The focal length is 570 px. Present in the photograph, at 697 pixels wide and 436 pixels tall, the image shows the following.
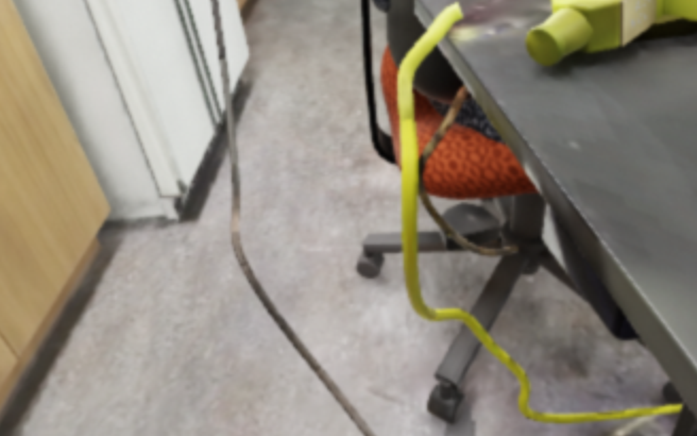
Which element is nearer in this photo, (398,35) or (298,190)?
(398,35)

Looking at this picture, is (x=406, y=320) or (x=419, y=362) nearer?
(x=419, y=362)

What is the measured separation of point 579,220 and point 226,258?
1198mm

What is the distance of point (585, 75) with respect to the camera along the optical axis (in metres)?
0.302

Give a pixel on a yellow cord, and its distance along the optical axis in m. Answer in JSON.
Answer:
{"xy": [406, 243], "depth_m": 0.375}

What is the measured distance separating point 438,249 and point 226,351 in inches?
18.48

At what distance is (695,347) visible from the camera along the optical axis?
172mm

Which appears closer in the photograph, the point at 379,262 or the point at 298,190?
the point at 379,262

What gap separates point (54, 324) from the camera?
4.047 ft

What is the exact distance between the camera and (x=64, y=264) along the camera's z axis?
1.163m

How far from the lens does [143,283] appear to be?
1318 millimetres

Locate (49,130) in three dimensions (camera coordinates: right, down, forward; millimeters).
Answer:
(-628, -182, 1131)

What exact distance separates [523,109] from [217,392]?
0.928 meters

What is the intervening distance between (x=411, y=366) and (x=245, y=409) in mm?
311

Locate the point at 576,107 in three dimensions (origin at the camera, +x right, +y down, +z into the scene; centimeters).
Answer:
(10.9, -5.3, 27.9)

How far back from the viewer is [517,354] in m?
1.058

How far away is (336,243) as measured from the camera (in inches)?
53.04

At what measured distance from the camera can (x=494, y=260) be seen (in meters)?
1.245
